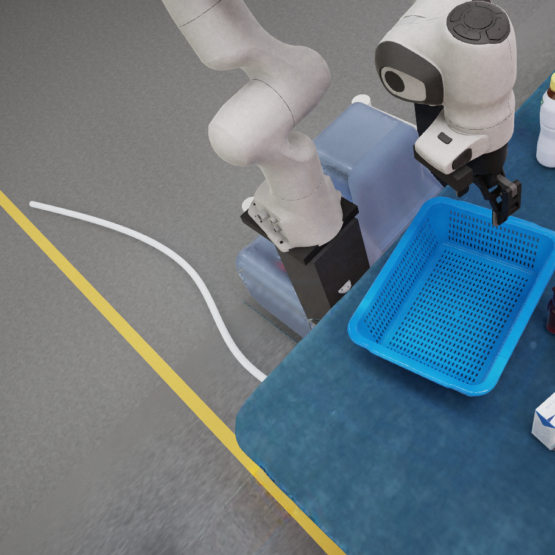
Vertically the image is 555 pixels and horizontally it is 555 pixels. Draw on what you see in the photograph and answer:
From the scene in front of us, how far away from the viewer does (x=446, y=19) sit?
2.457 feet

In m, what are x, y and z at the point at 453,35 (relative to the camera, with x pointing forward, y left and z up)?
(0.736, -0.199, 0.274)

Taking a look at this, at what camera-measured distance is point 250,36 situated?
3.423ft

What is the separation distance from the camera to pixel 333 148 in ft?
5.01

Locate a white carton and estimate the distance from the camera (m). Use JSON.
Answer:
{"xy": [548, 416], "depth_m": 0.977}

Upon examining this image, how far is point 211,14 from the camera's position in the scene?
3.308 ft

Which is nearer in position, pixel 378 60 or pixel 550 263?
pixel 378 60

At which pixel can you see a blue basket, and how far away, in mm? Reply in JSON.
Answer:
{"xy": [440, 213], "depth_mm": 1259}

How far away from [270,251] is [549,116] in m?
0.92

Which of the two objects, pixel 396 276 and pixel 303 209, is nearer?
pixel 396 276

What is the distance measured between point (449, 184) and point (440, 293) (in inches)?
16.56

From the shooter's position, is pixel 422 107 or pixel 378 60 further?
pixel 422 107

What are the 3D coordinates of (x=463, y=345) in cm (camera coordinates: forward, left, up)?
(118.2, -33.7, -12.4)

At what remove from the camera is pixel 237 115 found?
1078 millimetres

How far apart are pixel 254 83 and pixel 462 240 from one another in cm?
50.6

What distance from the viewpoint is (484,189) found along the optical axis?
928 millimetres

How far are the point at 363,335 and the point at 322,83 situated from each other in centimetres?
44.7

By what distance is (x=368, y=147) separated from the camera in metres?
1.50

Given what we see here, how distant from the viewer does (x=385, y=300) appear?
1.20 metres
